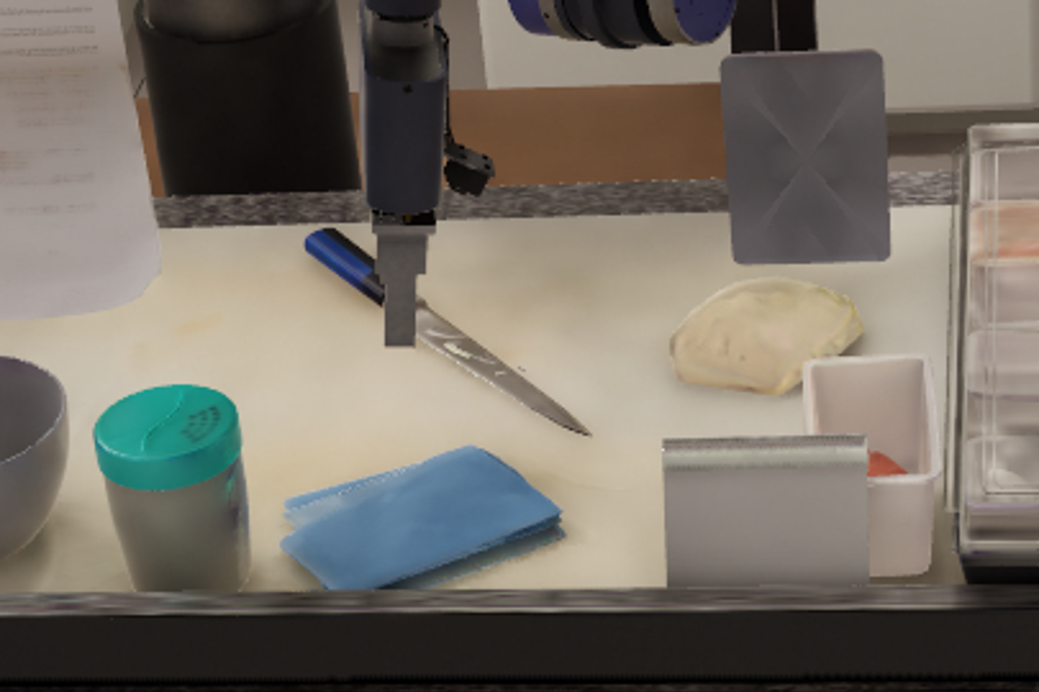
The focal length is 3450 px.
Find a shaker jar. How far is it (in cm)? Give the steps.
Position in the image: (157, 549)
Endpoints: (118, 541), (248, 521)
Size in the image = √((248 - 118)² + (541 - 521)²) = 132 px
Physical size ≈ 7.8 cm
Depth = focal length · physical size / size in the image = 3450 · 7.8 / 132 = 203.9 cm
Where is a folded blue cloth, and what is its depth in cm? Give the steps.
Position in the image: (347, 526)
Endpoints: (297, 561), (538, 489)
Size in the image = √((538 - 297)² + (561 - 489)²) = 252 px
Physical size ≈ 15.5 cm
Depth = focal length · physical size / size in the image = 3450 · 15.5 / 252 = 212.2 cm
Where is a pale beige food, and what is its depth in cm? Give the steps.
Position in the image: (729, 324)
Endpoints: (672, 335), (858, 335)
Size in the image = 858 - 672 = 186 px
Physical size ≈ 12.2 cm
Depth = focal length · physical size / size in the image = 3450 · 12.2 / 186 = 226.3 cm
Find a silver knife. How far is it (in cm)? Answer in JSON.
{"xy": [452, 339], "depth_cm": 229.4}
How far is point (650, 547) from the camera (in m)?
2.068
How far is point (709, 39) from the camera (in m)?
2.280
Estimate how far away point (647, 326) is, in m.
2.291
